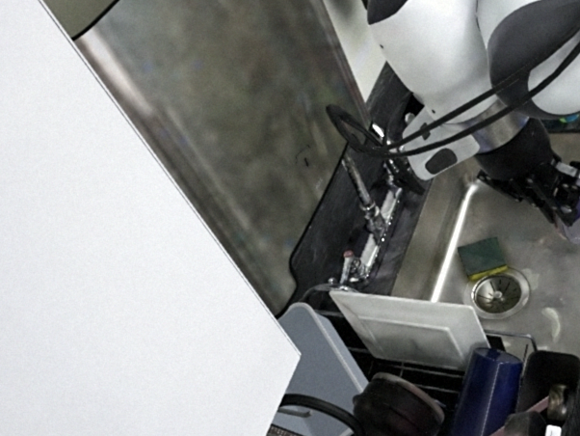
distance from the black round disc @ (x=404, y=409) to point (x=471, y=320) is roughly 12.7 centimetres
Point (x=197, y=278) is at a depth of 44.2 centimetres.
The distance from the white square plate @ (x=406, y=325) to point (x=528, y=273) is 50.1 centimetres.
Seen from the camera, point (x=528, y=273) lies further off than the black round disc @ (x=404, y=409) by about 48.6 centimetres.
Going straight from point (x=197, y=278) to point (x=409, y=403) covers 39.9 centimetres.
